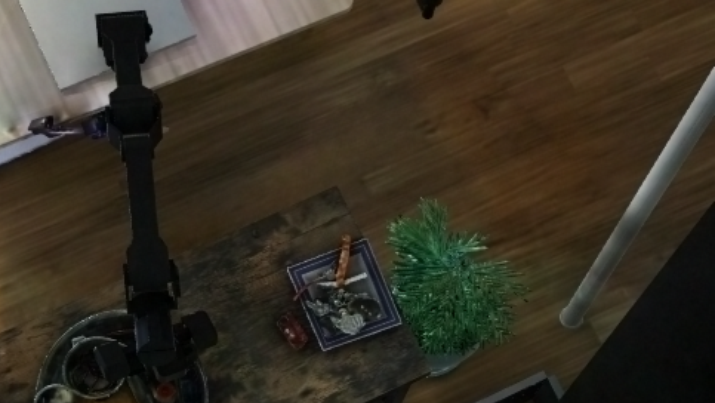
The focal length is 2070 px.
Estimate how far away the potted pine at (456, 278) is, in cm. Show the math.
Actual span: about 29.2 cm
Edges: (419, 207), (489, 343)
Span in pixels = sqrt((489 - 419)^2 + (343 - 207)^2) = 153 px
Distance from the camera = focal length * actual span / span in pixels = 2070 * 29.2 / 153 = 395.1 cm
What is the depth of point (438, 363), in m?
3.995
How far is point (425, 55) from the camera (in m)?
4.322
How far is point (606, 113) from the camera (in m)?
4.304
